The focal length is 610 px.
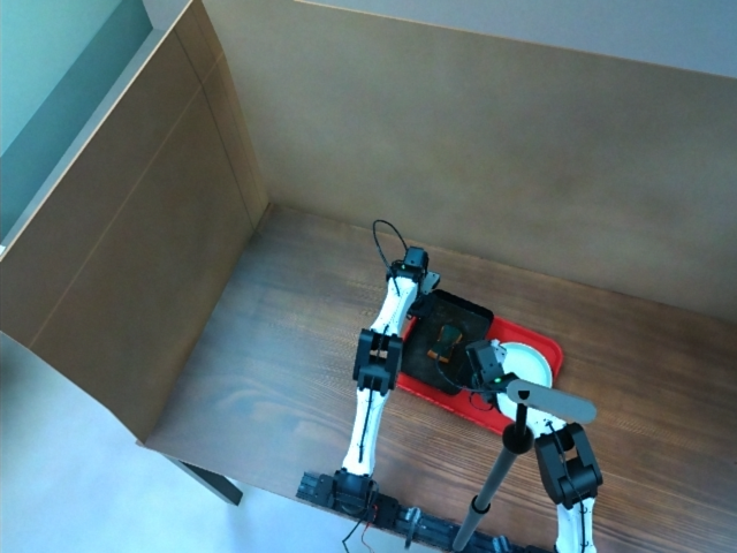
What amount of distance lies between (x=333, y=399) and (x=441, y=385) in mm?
286

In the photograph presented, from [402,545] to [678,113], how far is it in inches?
63.68

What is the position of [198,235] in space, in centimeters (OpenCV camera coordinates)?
(-43.3, -10.4, 154.8)

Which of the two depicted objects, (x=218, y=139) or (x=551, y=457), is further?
(x=218, y=139)

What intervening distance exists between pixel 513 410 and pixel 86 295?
0.874m

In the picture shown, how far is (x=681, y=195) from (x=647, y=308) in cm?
44.5

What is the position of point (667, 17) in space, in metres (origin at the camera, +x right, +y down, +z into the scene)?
(1.280, -1.108, 2.600)

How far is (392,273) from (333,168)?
0.443 metres

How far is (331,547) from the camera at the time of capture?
6.879 feet

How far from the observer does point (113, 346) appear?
1.311 m

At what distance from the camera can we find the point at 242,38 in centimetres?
138.4

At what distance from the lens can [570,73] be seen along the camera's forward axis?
1176 millimetres

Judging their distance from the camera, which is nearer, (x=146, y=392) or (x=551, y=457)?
(x=551, y=457)

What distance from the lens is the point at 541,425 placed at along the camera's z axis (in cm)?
113.3

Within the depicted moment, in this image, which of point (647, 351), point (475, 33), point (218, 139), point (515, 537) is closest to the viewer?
point (475, 33)

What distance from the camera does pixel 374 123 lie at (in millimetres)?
1469

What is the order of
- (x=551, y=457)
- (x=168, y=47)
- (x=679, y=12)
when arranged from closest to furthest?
(x=551, y=457) → (x=168, y=47) → (x=679, y=12)

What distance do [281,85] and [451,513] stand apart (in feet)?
3.614

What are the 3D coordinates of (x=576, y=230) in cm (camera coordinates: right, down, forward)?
(53.4, -11.7, 155.9)

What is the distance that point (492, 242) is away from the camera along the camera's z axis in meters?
1.717

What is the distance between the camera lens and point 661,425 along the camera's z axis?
1525 millimetres

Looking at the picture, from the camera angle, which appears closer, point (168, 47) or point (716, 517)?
point (168, 47)

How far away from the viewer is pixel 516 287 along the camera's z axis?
5.710 feet
